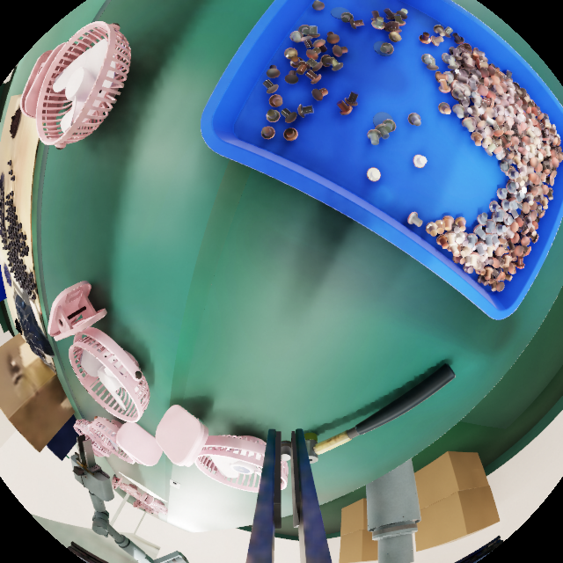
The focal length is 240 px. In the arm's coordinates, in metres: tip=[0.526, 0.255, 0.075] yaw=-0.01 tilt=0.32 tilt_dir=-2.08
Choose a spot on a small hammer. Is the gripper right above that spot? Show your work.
Small hammer: pixel (423, 390)
Going straight down, the gripper lands at: (304, 328)
Gap right in the image ≈ 0.152 m
Gap up in the image ≈ -0.067 m
Image right, in the arm's axes = (cos(yaw), sin(yaw)) = (cos(-0.01), sin(-0.01)) = (1.000, -0.010)
Image up, in the arm's axes = (-sin(yaw), cos(yaw)) = (0.010, 1.000)
Move = gap right · image right + gap up · image up = 0.152 · (1.000, -0.010) + (-0.067) · (0.010, 1.000) = (0.151, -0.069) m
New position = tip + move = (0.526, 0.255) + (0.151, -0.069) = (0.677, 0.186) m
Length of the move = √(0.151² + (-0.069)²) = 0.166 m
Lined up (within 0.02 m)? 0.166 ≥ 0.02, so no
